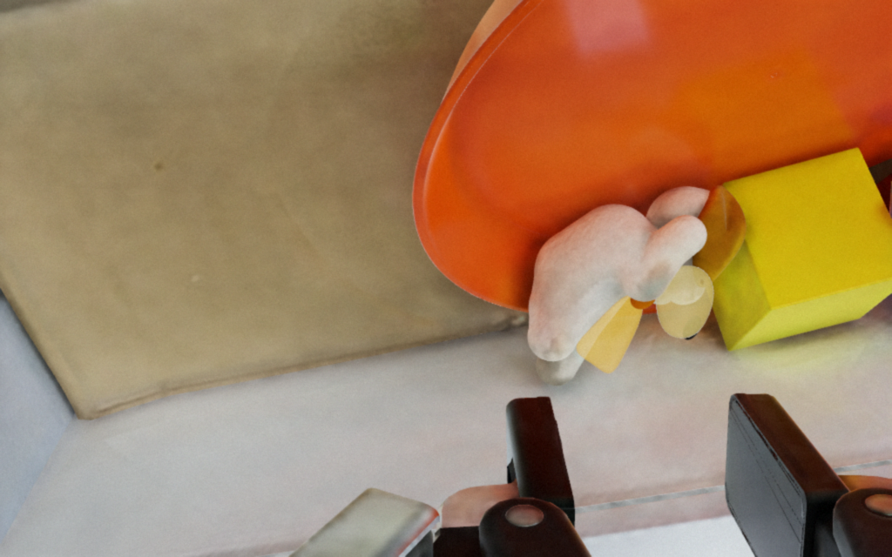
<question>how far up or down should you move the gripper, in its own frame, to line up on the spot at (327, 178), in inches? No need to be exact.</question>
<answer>up: 1 inch</answer>
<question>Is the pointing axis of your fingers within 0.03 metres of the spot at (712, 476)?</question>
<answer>nope</answer>
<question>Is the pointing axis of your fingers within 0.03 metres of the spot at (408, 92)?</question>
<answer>nope</answer>
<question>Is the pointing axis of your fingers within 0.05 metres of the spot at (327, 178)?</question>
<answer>nope</answer>
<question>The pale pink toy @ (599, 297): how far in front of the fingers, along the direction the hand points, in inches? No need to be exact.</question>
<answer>4 inches</answer>
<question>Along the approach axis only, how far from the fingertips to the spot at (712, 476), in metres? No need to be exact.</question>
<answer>0.06 metres</answer>
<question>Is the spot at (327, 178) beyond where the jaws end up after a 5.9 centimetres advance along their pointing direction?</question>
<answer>yep</answer>
